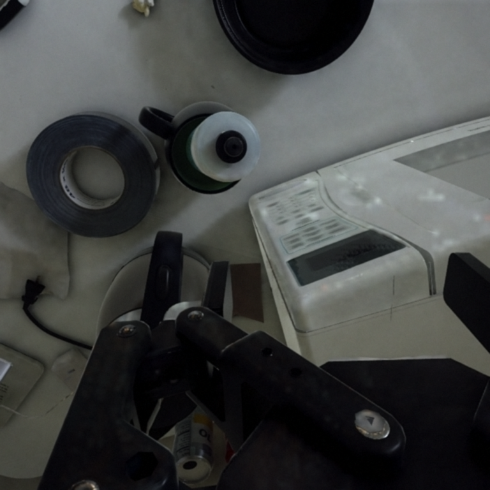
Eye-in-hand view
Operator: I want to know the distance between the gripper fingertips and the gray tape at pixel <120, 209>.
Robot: 39.1 centimeters
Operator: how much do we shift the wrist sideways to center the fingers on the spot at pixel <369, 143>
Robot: right 13.3 centimeters
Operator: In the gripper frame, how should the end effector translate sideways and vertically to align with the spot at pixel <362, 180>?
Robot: right 9.5 centimeters, down 3.4 centimeters
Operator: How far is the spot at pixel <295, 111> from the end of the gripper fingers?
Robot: 40.4 centimeters
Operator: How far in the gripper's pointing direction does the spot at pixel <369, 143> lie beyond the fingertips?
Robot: 41.4 centimeters
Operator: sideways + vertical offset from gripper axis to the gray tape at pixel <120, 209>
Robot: left 20.0 centimeters, down 7.9 centimeters
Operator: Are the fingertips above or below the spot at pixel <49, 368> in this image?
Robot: above
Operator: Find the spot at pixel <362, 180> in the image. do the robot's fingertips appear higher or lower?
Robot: lower
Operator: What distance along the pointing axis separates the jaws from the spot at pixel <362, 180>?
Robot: 29.7 centimeters
